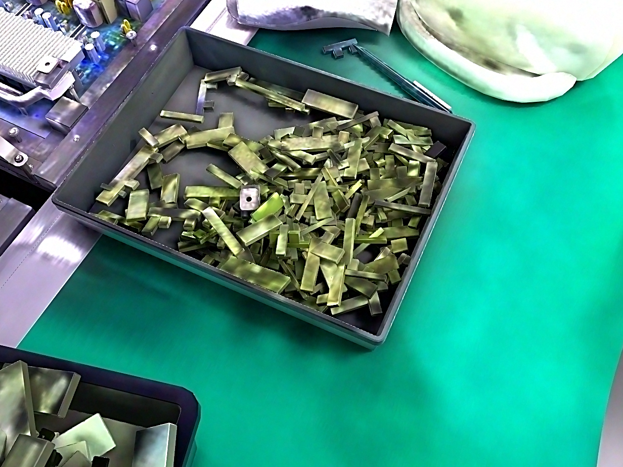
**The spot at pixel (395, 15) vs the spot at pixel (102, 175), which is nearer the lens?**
Weighing the spot at pixel (395, 15) against the spot at pixel (102, 175) for camera distance, the nearer is the spot at pixel (102, 175).

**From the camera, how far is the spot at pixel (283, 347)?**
The camera depth at the spot at pixel (283, 347) is 413mm.

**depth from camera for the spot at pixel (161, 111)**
Relative to the camera, the spot at pixel (161, 111) sits at a depth of 485mm.

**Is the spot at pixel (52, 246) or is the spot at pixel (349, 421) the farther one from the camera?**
Given the spot at pixel (52, 246) and the spot at pixel (349, 421), the farther one from the lens is the spot at pixel (52, 246).

